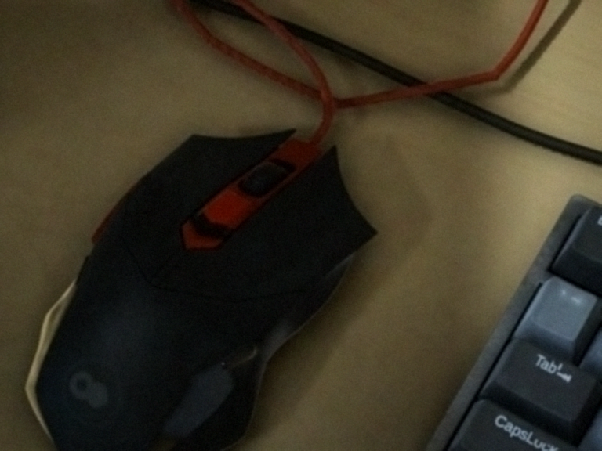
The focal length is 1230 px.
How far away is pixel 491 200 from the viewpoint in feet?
1.255

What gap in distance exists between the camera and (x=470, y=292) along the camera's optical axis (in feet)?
1.205

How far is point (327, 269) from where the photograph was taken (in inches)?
13.51

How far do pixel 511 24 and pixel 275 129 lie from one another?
0.089m

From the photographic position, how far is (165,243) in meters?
0.336

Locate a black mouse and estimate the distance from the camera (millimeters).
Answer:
(161, 277), 329 millimeters

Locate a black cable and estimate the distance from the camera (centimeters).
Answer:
(563, 149), 38.7 centimeters

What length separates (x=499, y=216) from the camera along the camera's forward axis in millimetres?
380

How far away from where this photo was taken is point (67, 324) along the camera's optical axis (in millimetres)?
333

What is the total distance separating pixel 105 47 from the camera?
41.8 cm

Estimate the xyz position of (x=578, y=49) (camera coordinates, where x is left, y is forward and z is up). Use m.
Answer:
(-0.093, 0.410, 0.059)

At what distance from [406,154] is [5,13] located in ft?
0.490

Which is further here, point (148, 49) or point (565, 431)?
point (148, 49)

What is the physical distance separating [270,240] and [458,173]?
7.7 cm

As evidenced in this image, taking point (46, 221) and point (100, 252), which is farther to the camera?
point (46, 221)

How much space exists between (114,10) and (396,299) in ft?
0.480

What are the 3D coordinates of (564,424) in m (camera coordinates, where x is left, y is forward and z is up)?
(-0.067, 0.312, -0.051)

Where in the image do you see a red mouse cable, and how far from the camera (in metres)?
(237,56), 0.410 metres

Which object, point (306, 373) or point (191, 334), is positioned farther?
point (306, 373)

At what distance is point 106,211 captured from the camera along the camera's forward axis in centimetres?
38.6
